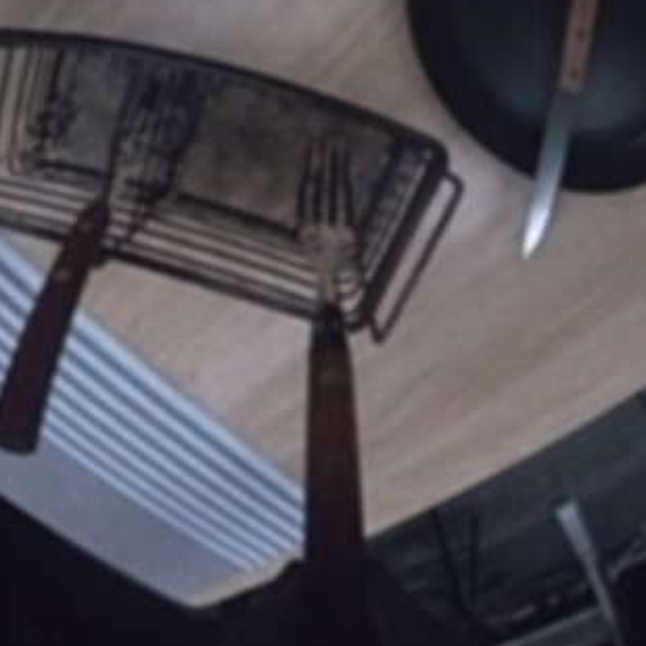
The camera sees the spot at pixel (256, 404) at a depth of 361 mm.
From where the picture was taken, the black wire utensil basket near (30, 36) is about 121 mm away.
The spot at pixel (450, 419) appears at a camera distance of 367 mm.
